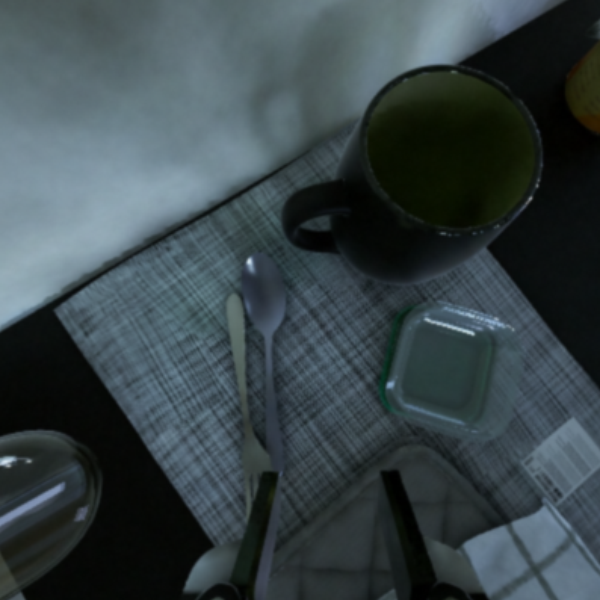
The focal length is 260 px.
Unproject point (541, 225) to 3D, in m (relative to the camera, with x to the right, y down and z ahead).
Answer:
(0.225, -0.068, 0.223)

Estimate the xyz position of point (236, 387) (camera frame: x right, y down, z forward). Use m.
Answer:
(-0.050, 0.074, 0.218)

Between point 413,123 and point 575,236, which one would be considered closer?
point 413,123

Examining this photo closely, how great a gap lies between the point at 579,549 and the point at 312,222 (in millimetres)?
312

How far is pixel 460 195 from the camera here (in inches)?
7.36

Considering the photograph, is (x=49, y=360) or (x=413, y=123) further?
(x=49, y=360)

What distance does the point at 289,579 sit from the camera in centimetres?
18.1

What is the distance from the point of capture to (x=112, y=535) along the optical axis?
0.208 metres

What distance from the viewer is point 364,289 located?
224mm

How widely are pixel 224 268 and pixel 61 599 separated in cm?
28.0

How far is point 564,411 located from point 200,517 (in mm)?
313

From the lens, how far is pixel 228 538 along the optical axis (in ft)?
0.656

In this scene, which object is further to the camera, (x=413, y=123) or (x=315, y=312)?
(x=315, y=312)

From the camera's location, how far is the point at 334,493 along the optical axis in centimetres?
20.0

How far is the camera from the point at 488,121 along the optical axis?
0.458 ft

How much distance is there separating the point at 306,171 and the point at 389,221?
0.484 feet

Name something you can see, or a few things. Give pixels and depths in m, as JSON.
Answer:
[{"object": "clear food container", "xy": [454, 371], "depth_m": 0.201}, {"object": "black mug", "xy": [401, 185], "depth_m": 0.216}, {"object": "silver utensil", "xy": [260, 307], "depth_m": 0.223}]

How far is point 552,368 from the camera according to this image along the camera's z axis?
202 mm
